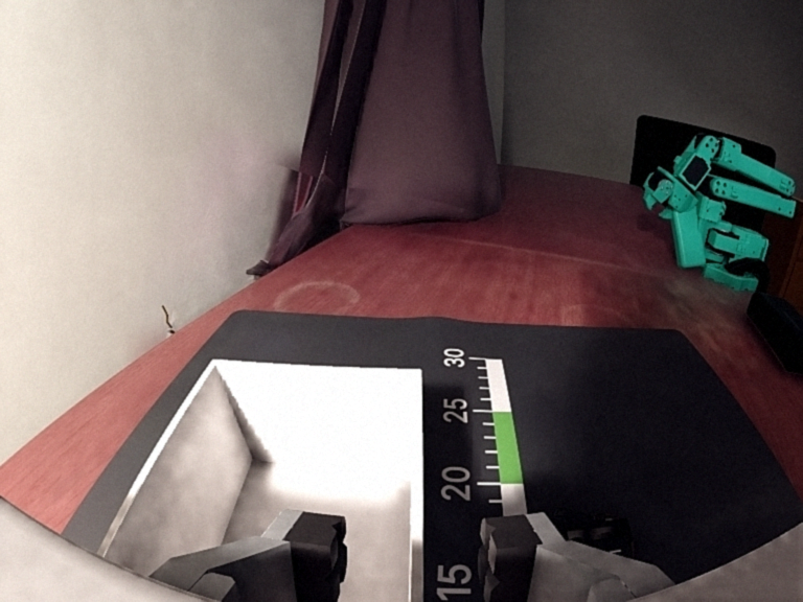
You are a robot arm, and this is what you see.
Pointing the TCP at the spot at pixel (219, 177) means moving it in the image up.
You point straight at the spot at pixel (161, 400) after moving 6.3 in to the left and 0.2 in up.
Horizontally, the spot at pixel (219, 177) is offset from the gripper to the left.
The spot at pixel (700, 427) lies to the gripper's right.
Along the camera's viewing axis, the spot at pixel (219, 177) is 12.4 in out.
The spot at pixel (161, 400) appears at a camera distance of 7.8 in.
